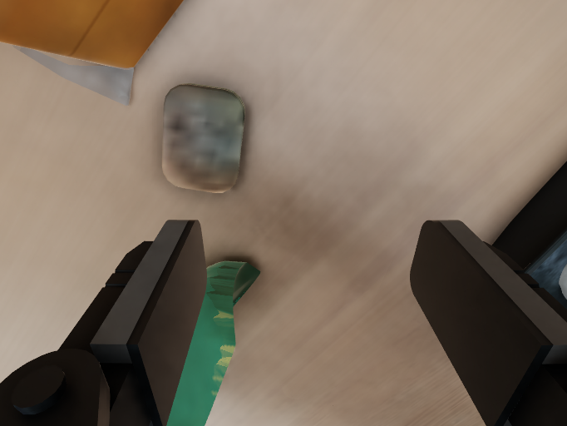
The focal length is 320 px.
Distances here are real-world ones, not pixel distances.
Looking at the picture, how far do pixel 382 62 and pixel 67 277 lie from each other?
0.223m

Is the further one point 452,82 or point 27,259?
point 27,259

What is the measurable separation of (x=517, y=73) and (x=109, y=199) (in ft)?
0.755

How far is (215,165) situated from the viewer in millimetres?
164

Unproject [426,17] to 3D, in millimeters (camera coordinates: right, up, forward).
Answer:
(68, 93, 152)

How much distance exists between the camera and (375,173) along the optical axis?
18.5 cm

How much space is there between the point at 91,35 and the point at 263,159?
92 millimetres

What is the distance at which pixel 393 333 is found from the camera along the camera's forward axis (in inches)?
9.60

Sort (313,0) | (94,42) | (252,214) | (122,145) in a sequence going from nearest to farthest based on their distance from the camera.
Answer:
1. (94,42)
2. (313,0)
3. (122,145)
4. (252,214)

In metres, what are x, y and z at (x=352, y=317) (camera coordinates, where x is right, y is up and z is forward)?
(0.050, -0.076, 0.233)

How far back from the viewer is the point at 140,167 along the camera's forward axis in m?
0.172

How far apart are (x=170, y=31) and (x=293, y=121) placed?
72 millimetres

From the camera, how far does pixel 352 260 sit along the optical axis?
0.211m

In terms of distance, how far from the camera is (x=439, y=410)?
11.48 inches

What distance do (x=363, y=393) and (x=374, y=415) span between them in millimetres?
34

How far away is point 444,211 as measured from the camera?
0.658 feet

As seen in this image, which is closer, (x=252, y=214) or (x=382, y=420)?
(x=252, y=214)

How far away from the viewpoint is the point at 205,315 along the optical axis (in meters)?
0.144

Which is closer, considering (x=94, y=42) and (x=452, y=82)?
(x=94, y=42)

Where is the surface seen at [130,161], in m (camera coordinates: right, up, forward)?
(-0.083, 0.028, 0.171)

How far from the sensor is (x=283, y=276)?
8.37 inches

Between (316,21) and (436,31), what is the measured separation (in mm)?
59

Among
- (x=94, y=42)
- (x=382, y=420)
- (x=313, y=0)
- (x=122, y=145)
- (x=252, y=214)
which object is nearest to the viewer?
(x=94, y=42)
